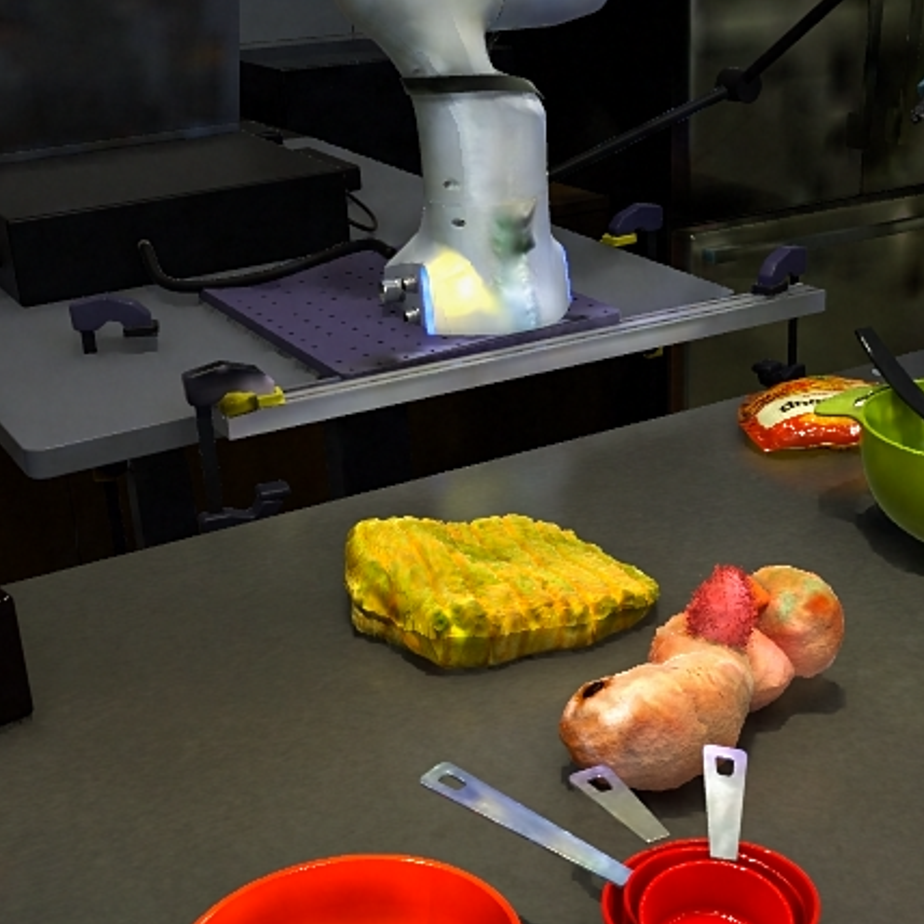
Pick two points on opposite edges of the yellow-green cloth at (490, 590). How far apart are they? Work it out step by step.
Actual size: about 19.1 cm
Endpoints: (349, 594), (658, 587)
Size in the image = sqrt((658 - 349)^2 + (594 - 587)^2) = 309 px
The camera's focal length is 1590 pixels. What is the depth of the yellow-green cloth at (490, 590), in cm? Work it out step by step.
Distance = focal length * actual size / size in the image = 1590 * 19.1 / 309 = 98.3 cm
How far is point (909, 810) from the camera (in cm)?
79.5
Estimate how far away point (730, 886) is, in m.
0.682
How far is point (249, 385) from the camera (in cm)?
124.4
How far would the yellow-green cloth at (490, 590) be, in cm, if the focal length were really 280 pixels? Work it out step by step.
Distance = focal length * actual size / size in the image = 280 * 19.1 / 309 = 17.3 cm
